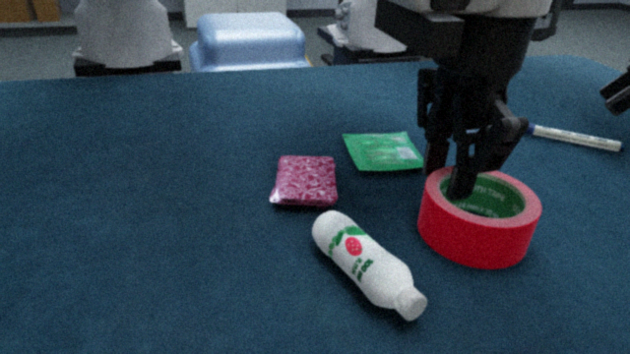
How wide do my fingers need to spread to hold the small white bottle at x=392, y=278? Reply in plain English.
3.4 cm, roughly.
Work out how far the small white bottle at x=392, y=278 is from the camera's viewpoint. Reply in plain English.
About 31.5 cm from the camera.
